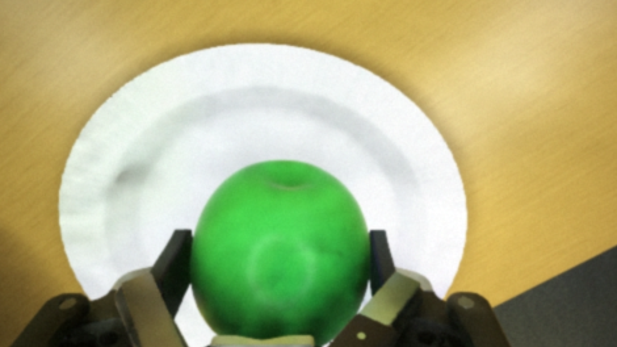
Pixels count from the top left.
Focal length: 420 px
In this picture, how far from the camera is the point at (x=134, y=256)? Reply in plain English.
The depth is 25.9 cm.
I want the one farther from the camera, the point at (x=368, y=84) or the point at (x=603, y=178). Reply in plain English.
I think the point at (x=603, y=178).
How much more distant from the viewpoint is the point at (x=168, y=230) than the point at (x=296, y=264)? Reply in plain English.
11.1 cm, approximately.
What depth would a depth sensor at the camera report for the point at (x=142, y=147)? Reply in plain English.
22.5 cm or so.
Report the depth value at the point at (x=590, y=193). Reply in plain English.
25.0 cm, roughly.
